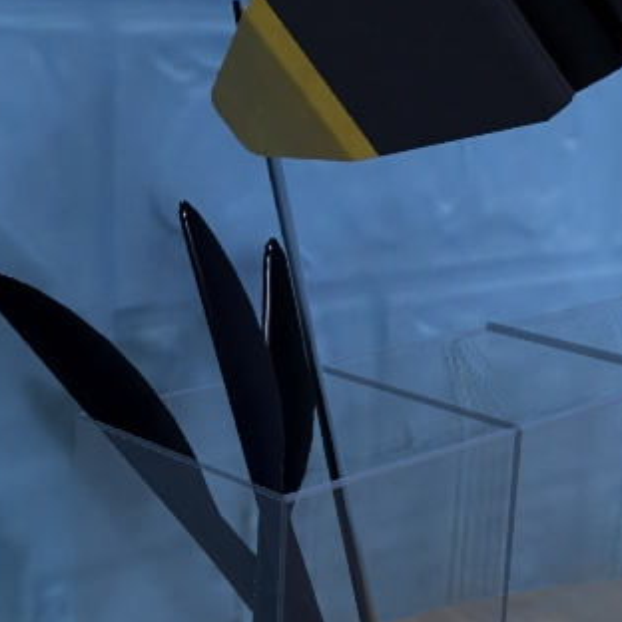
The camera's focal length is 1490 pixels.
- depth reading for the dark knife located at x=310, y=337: 0.314 metres
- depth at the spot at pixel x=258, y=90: 0.275 metres
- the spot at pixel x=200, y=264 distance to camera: 0.368 metres
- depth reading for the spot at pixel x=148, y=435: 0.340 metres
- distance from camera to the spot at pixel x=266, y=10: 0.259 metres
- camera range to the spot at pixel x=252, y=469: 0.354 metres
